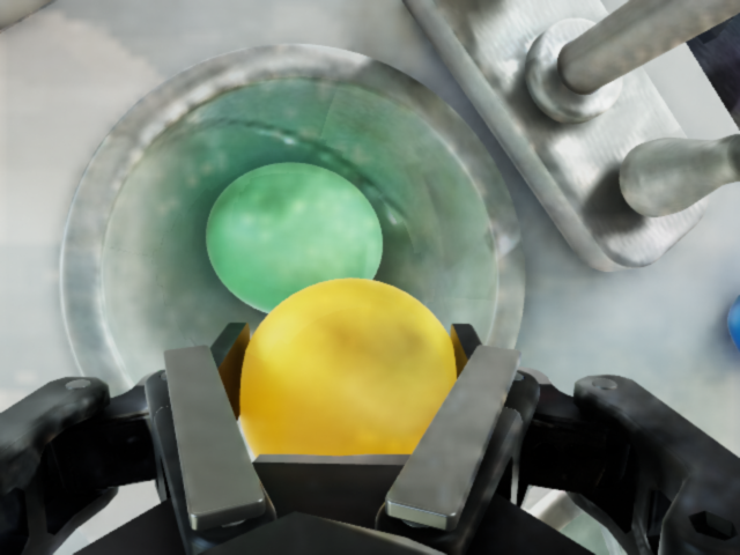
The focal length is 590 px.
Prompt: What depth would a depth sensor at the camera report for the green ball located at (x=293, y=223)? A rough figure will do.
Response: about 8 inches

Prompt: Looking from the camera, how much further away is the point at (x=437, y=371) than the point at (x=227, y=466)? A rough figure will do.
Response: about 3 inches

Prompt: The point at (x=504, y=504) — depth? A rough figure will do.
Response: about 4 inches

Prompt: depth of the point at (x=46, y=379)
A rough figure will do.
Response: about 7 inches

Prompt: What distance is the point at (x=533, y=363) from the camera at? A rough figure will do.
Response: about 9 inches

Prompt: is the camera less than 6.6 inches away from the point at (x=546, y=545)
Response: yes

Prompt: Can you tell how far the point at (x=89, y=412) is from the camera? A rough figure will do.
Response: about 5 inches

